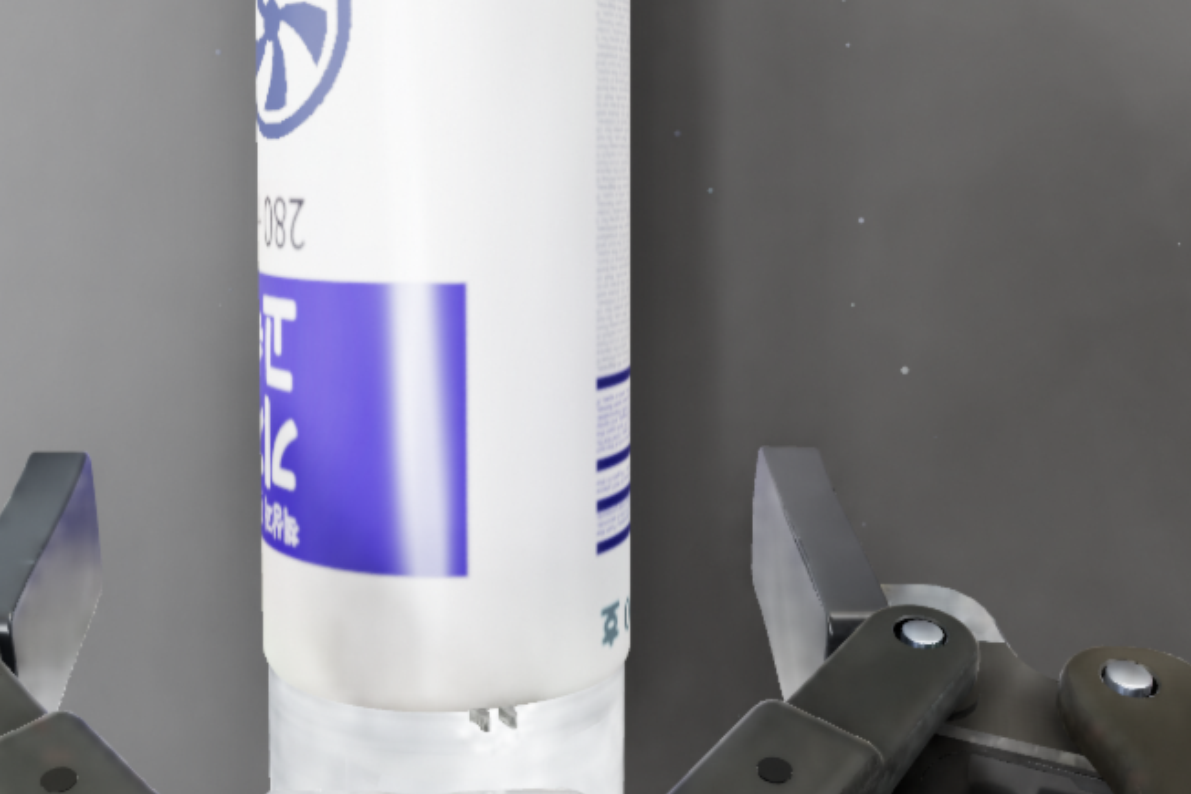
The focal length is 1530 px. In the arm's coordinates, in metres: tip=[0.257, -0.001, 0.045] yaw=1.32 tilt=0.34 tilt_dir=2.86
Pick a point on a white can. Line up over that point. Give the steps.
White can: at (435, 420)
Going straight down, the gripper lands at: (431, 444)
Gap right in the picture ≈ 0.001 m
Gap up in the picture ≈ 0.003 m
Picture right, in the arm's axes = (cos(yaw), sin(yaw)) = (cos(1.32), sin(1.32)) = (0.248, 0.969)
Picture up, in the arm's axes = (-sin(yaw), cos(yaw)) = (-0.969, 0.248)
Move = gap right * picture right + gap up * picture up = 0.001 * (0.248, 0.969) + 0.003 * (-0.969, 0.248) = (-0.003, 0.002) m
Goal = tip + move = (0.257, -0.001) + (-0.003, 0.002) = (0.254, 0.001) m
Length of the move = sqrt((-0.003)^2 + 0.002^2) = 0.004 m
Already lined up (within 0.02 m)? 0.004 < 0.02, so yes
